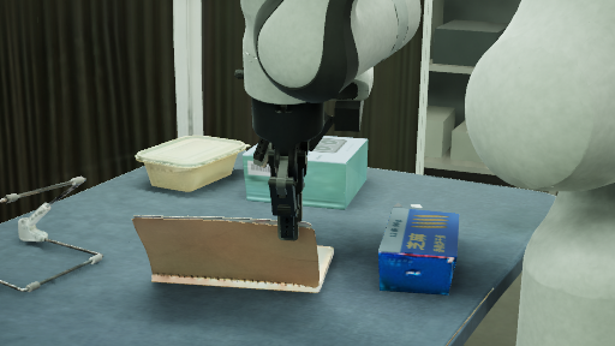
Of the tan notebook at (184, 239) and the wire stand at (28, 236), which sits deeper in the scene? the wire stand
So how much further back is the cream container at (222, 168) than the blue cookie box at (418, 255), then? approx. 0.48 meters
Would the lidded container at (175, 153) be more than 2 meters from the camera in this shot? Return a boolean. false
